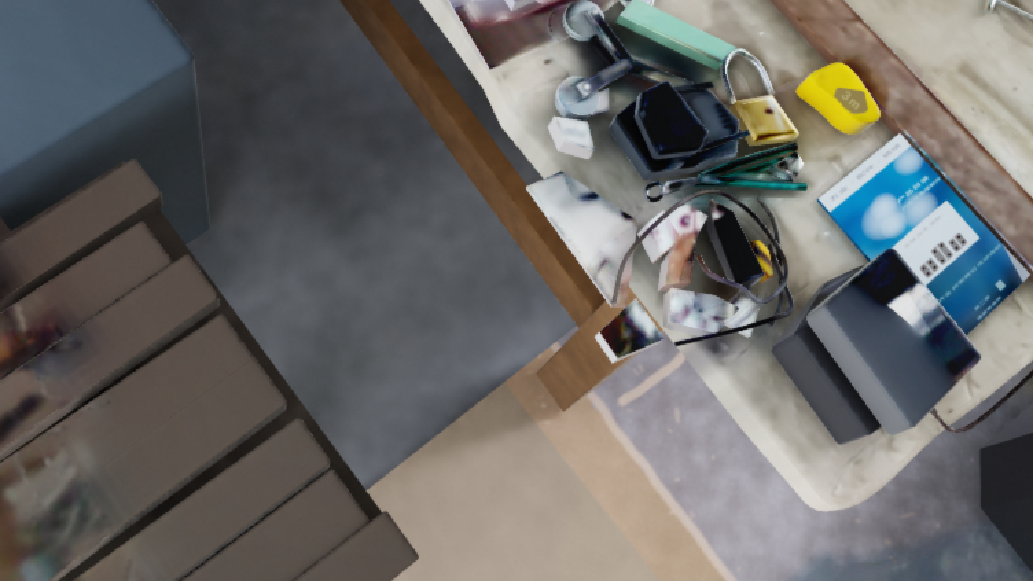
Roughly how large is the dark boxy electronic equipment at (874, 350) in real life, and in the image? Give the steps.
Actual size ≈ 13.9 cm
Opposite edges: (809, 404), (936, 300)
Size in the image = √((936 - 809)² + (404 - 300)²) = 164 px
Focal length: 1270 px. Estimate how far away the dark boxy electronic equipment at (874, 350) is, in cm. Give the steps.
Depth = focal length × actual size / size in the image = 1270 × 13.9 / 164 = 107.6 cm
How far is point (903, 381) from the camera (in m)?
1.00
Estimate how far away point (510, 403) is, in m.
1.88
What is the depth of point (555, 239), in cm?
166.6
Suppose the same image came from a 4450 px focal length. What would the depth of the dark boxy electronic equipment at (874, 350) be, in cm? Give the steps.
Depth = focal length × actual size / size in the image = 4450 × 13.9 / 164 = 377.2 cm
